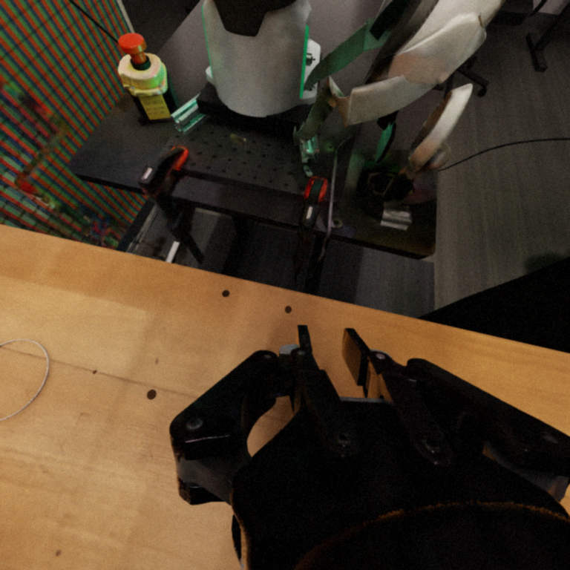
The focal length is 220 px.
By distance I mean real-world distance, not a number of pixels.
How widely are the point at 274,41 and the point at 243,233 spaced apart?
94.6cm

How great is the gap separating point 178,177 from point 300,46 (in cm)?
25.0

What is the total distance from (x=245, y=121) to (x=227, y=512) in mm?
498

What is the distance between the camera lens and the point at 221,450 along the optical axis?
2.73 inches

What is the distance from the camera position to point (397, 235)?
13.38 inches

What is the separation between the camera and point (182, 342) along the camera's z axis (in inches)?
10.17

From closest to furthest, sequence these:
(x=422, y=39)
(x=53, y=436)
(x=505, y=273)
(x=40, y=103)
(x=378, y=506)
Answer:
(x=378, y=506), (x=422, y=39), (x=53, y=436), (x=40, y=103), (x=505, y=273)

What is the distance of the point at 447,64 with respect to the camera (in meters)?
0.183

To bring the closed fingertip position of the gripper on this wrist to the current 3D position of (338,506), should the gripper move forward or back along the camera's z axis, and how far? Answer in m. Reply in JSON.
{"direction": "back", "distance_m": 0.113}

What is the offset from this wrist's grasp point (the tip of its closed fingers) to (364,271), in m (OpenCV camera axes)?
(0.415, -0.117, 1.083)

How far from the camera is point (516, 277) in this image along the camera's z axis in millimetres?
1263

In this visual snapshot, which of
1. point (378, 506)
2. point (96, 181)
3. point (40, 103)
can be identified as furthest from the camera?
point (40, 103)

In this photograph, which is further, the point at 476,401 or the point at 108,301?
the point at 108,301

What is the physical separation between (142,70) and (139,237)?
1.082m

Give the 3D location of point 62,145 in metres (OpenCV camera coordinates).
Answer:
(-0.761, -0.479, 0.770)

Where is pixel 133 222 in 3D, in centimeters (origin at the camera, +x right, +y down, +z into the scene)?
(-89.1, -37.0, 132.7)

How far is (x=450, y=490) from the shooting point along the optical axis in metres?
0.060

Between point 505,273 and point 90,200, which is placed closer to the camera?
point 90,200

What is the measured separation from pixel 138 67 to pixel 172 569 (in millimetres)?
622

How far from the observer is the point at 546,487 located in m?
0.068

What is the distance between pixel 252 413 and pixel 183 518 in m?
0.203

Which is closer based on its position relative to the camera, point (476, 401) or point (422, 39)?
point (476, 401)

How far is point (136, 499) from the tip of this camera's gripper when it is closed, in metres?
0.232

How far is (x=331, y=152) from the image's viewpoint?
378 millimetres

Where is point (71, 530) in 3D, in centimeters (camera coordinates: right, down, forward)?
(-18.8, 21.6, 19.8)

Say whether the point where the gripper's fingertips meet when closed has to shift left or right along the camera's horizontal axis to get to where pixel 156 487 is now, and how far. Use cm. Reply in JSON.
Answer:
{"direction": "left", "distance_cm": 14.9}

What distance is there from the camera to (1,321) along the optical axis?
26.1 cm
